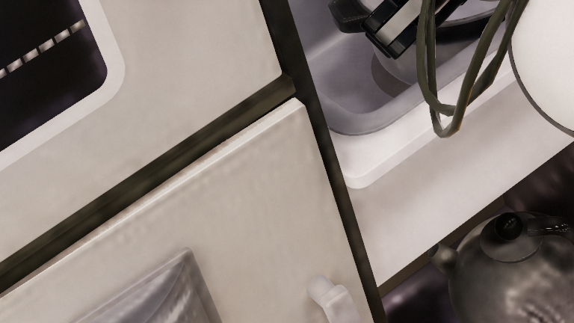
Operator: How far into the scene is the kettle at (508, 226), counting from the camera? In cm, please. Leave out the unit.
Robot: 118.6
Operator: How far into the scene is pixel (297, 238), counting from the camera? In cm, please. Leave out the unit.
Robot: 79.8
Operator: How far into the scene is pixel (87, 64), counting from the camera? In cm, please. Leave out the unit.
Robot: 67.2
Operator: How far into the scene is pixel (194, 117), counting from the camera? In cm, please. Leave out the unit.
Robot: 72.3
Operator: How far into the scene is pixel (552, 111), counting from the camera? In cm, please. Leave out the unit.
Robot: 61.1
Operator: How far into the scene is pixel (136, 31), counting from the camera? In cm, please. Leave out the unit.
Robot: 67.9
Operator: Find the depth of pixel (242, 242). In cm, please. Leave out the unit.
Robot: 77.7
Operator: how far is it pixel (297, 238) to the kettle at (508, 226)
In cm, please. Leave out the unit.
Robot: 42.4
